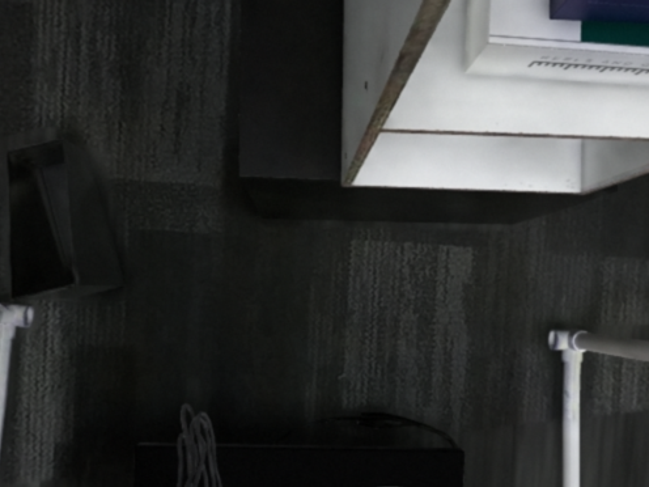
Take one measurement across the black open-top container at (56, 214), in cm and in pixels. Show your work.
Real span ≈ 26.5 cm
Opposite edges: (57, 138), (67, 298)
Apparent span = √((67 − 57)² + (298 − 138)²) = 160 px
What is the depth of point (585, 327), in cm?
141.2
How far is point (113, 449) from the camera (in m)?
1.337
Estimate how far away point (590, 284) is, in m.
1.409
